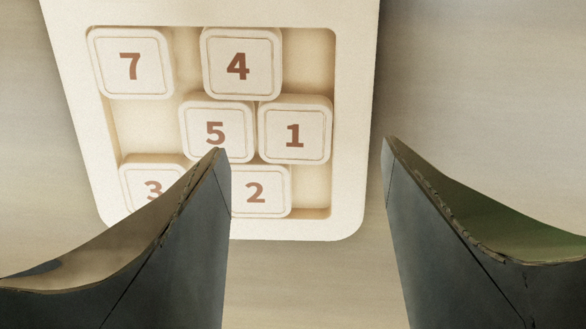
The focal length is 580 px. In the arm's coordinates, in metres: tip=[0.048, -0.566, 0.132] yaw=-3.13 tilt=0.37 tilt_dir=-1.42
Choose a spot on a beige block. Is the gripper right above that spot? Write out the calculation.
Beige block: at (227, 55)
Where the gripper would land: (309, 23)
Offset right in the image ≈ -0.028 m
Offset up in the image ≈ -0.008 m
Image right, in the arm's axes = (cos(yaw), sin(yaw)) = (cos(-3.13), sin(-3.13)) = (-1.000, -0.012)
Image up, in the arm's axes = (-sin(yaw), cos(yaw)) = (0.012, -1.000)
Move = offset right × image right + offset up × image up = -0.028 × (-1.000, -0.012) + (-0.008) × (0.012, -1.000) = (0.028, 0.008) m
New position = tip + move = (0.048, -0.566) + (0.028, 0.008) = (0.076, -0.558) m
Length of the move = √(0.028² + 0.008²) = 0.029 m
Lined up (within 0.02 m)? 0.029 ≥ 0.02, so no
